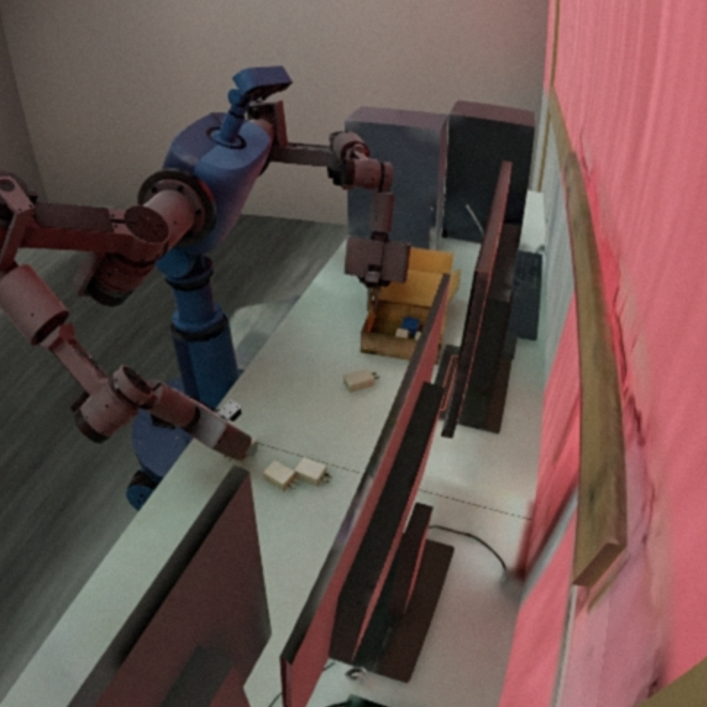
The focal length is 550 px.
The camera sees pixel (197, 215) at a depth of 99.2 cm.
Measured from the camera, the black monitor near (471, 390) is 108.5 cm away.
In camera coordinates, pixel (466, 138) has a depth of 141.3 cm.
The black monitor near (471, 390) and pixel (466, 138) sit about 74.3 cm from each other.
